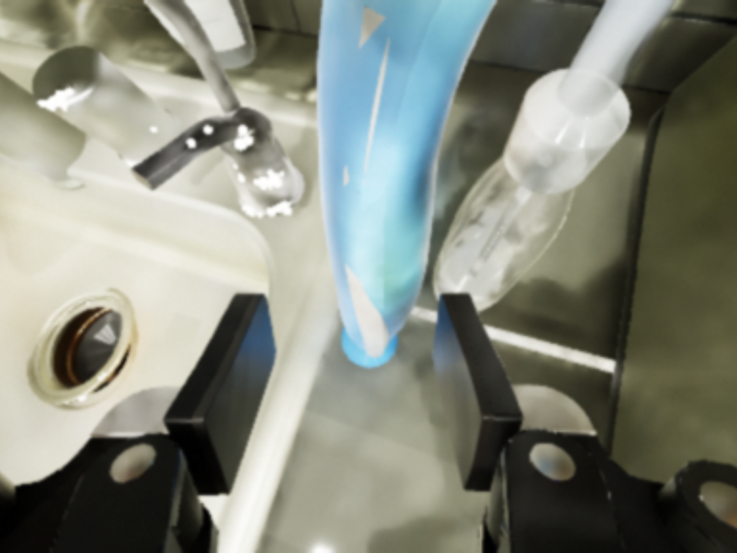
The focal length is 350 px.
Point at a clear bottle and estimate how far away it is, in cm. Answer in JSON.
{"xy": [526, 202], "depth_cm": 9.5}
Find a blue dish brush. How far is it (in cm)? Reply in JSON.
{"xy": [390, 129], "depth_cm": 3.5}
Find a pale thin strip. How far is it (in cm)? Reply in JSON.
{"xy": [519, 338], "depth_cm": 19.0}
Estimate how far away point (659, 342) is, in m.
0.148
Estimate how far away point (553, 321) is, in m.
0.197
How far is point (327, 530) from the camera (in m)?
0.179
